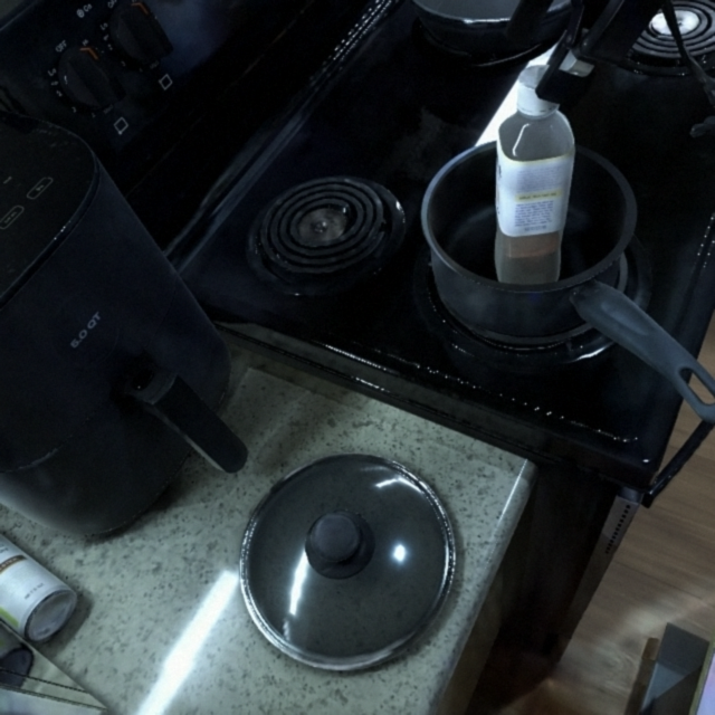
- what depth is the black appliance at (129, 458) at
(in centimetres)
= 59.3
- what depth is the grey saucepan at (594, 202) at
(in centimetres)
= 65.6
- what depth is the bottle at (541, 169) at
(in centimetres)
= 51.4
- what depth is the point at (137, 659) at
(in centimetres)
= 58.0
